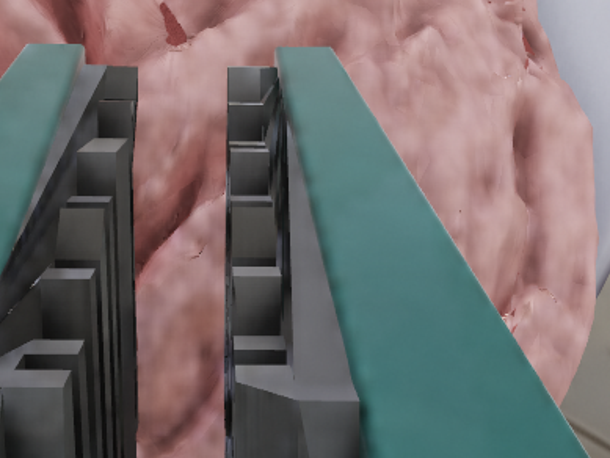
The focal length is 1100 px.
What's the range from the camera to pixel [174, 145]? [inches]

3.9 in

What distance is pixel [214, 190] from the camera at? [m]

0.104 m

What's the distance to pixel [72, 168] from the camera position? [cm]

5.4 cm

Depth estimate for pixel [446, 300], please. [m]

0.043 m

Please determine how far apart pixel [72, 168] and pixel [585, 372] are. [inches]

32.9 in

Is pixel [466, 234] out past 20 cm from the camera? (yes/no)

No

